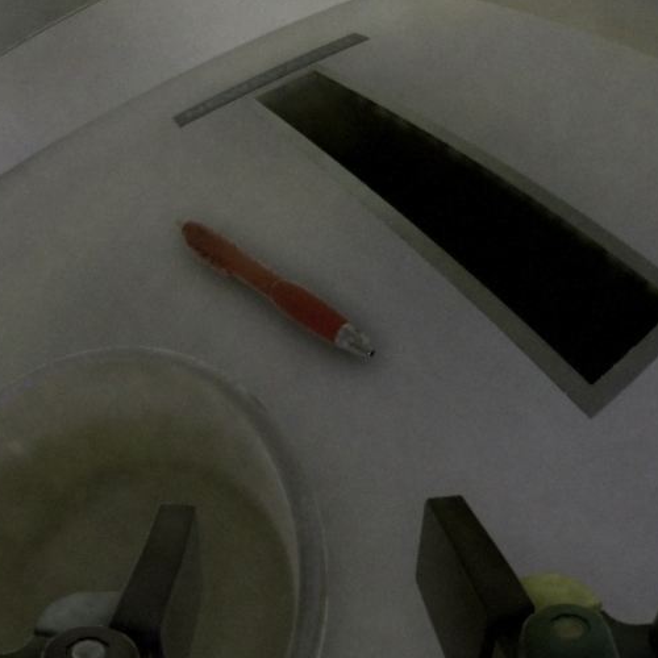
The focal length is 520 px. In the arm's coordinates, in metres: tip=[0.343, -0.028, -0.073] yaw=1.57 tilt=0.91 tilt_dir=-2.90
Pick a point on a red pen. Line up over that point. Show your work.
Red pen: at (334, 328)
Spot straight below the gripper: (323, 553)
Error right in the picture ~ 0.001 m
Error up in the picture ~ 0.090 m
Picture right, in the arm's axes = (cos(yaw), sin(yaw)) = (cos(1.57), sin(1.57)) = (0.001, 1.000)
Picture up, in the arm's axes = (-sin(yaw), cos(yaw)) = (-1.000, 0.001)
Move = error right * picture right + error up * picture up = 0.001 * (0.001, 1.000) + 0.090 * (-1.000, 0.001) = (-0.090, 0.001) m
Goal = tip + move = (0.343, -0.028) + (-0.090, 0.001) = (0.253, -0.027) m
Distance to move = sqrt((-0.090)**2 + 0.001**2) = 0.090 m
Lined up to begin with (within 0.02 m)? 0.090 >= 0.02, so no
